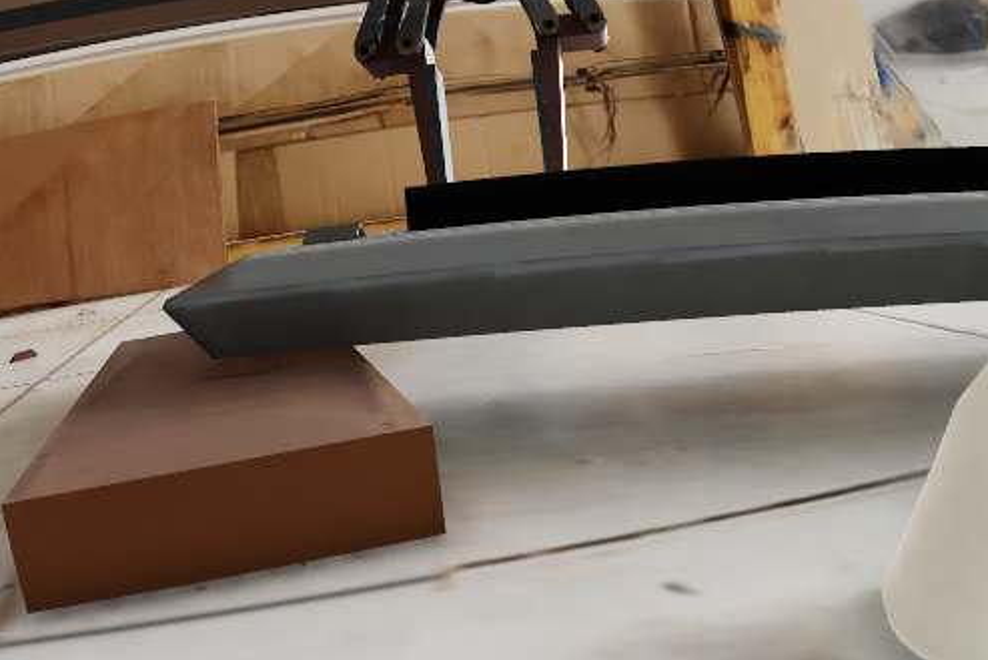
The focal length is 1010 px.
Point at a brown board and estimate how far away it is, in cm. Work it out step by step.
Location: (231, 454)
Edges: (10, 490), (420, 413)
Span in pixels = √((420 − 10)² + (490 − 413)²) = 417 px
Real span ≈ 6.7 cm
Distance = focal length × real span ÷ span in pixels = 1010 × 6.7 ÷ 417 = 16.2 cm
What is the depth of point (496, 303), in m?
0.218
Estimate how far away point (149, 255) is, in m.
0.964
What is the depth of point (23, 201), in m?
0.947
